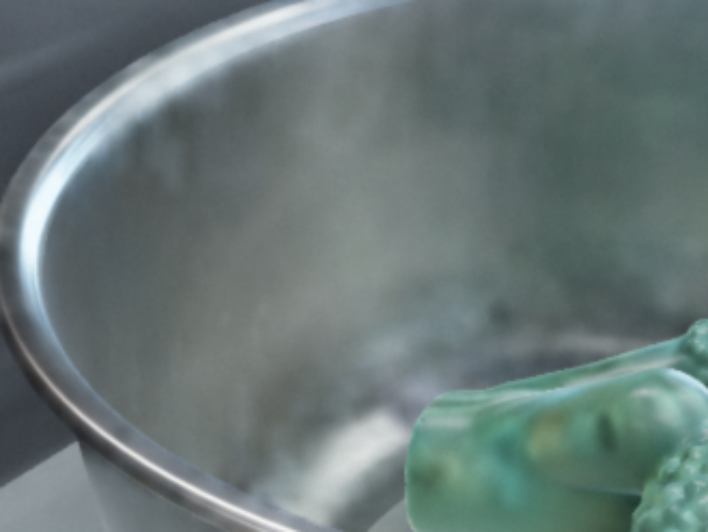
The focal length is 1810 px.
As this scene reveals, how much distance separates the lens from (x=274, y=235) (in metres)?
0.194

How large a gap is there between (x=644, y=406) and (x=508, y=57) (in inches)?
2.59

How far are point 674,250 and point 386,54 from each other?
0.139ft

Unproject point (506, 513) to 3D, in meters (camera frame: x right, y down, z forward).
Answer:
(0.014, 0.022, 0.161)

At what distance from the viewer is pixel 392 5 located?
0.196m

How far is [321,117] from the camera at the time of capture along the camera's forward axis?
0.195 meters

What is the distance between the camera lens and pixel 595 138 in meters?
0.208

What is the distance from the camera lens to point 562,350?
21.2cm

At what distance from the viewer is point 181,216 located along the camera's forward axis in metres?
0.182

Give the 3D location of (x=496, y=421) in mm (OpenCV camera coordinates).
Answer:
(13, 14, 162)

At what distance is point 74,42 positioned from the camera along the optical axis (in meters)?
0.196

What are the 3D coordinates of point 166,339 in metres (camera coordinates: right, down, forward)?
(-0.019, 0.007, 0.180)

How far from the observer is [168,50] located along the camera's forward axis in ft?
0.591

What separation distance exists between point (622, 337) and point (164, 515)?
0.323 ft

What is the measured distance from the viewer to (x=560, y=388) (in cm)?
16.0

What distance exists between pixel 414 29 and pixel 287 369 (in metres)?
0.040
